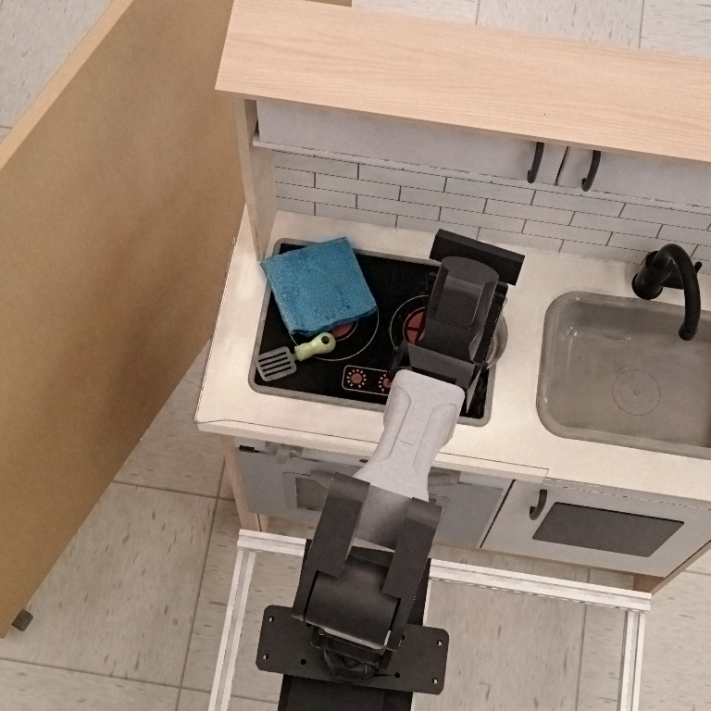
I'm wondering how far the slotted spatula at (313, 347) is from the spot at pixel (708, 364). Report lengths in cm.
The spot at pixel (708, 364) and the slotted spatula at (313, 347) sit about 49 cm from each other.
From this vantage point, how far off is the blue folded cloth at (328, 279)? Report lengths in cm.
The blue folded cloth at (328, 279) sits 161 cm from the camera.
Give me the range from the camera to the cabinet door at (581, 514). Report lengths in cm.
Measured from the camera, the cabinet door at (581, 514) is 169 cm away.
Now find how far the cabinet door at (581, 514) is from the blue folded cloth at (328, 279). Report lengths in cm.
The cabinet door at (581, 514) lies at a distance from the blue folded cloth at (328, 279) of about 43 cm.
